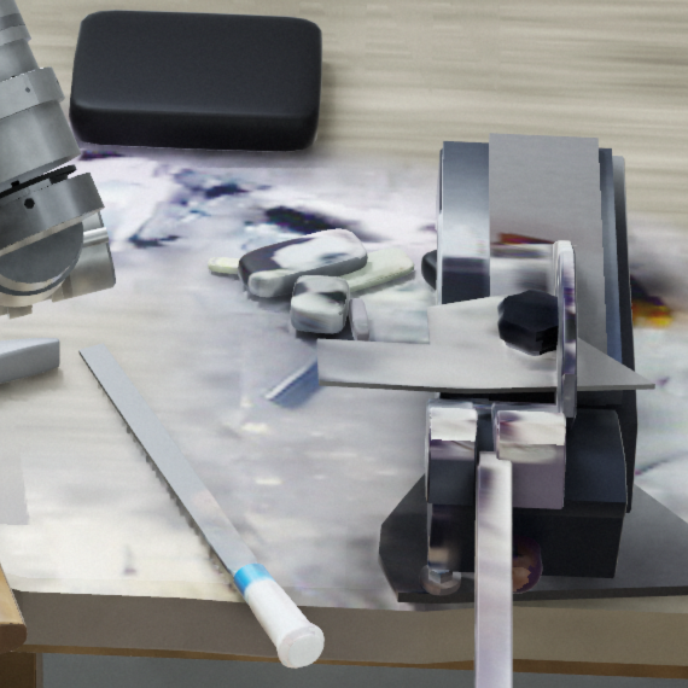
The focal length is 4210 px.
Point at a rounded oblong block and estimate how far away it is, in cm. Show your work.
Location: (344, 248)
Edges: (241, 279), (363, 246)
Size in the image = √((363 - 241)² + (279 - 246)²) = 126 px
Actual size ≈ 8.9 cm
Depth = focal length · actual size / size in the image = 4210 · 8.9 / 126 = 297.4 cm
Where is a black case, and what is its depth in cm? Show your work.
Location: (244, 79)
Edges: (72, 76), (321, 85)
Size in the image = √((321 - 72)² + (85 - 76)²) = 249 px
Actual size ≈ 17.8 cm
Depth = focal length · actual size / size in the image = 4210 · 17.8 / 249 = 301.0 cm
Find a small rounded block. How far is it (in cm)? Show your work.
Location: (319, 302)
Edges: (291, 300), (347, 307)
Size in the image = √((347 - 291)² + (307 - 300)²) = 56 px
Actual size ≈ 3.8 cm
Depth = focal length · actual size / size in the image = 4210 · 3.8 / 56 = 285.7 cm
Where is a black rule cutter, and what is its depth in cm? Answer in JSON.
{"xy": [505, 199], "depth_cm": 279.9}
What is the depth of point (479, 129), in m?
3.038
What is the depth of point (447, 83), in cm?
308.3
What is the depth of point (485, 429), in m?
2.605
